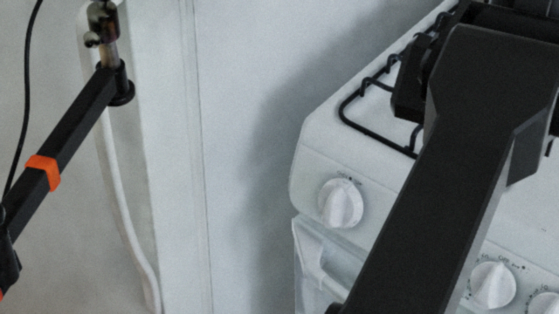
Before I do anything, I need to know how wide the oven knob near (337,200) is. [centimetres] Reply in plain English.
5.7 centimetres wide.
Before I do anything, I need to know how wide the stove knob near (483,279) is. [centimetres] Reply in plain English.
5.1 centimetres wide.
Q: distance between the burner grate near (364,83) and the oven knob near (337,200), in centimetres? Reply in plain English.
I get 15.8 centimetres.
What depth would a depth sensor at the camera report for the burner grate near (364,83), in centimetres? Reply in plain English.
That's 115.9 centimetres.
